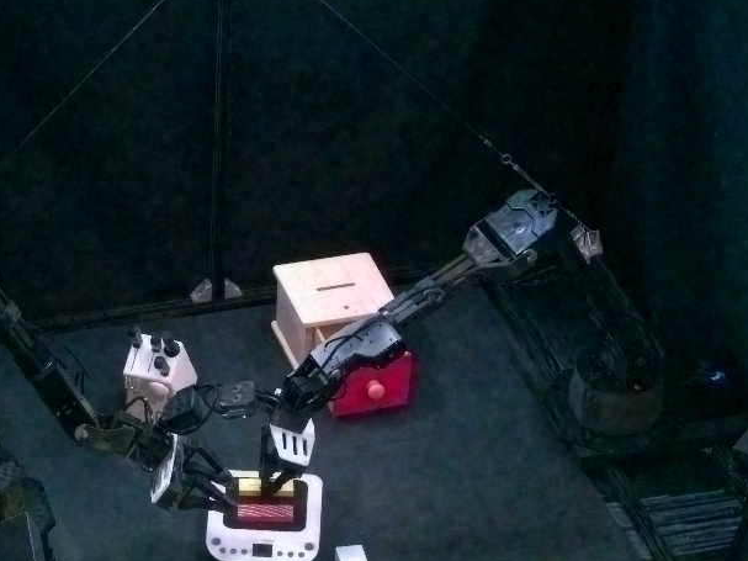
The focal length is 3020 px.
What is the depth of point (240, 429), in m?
4.338
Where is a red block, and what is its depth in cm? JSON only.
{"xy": [285, 512], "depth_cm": 412.5}
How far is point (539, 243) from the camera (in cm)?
402.0
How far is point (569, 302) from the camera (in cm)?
462.2
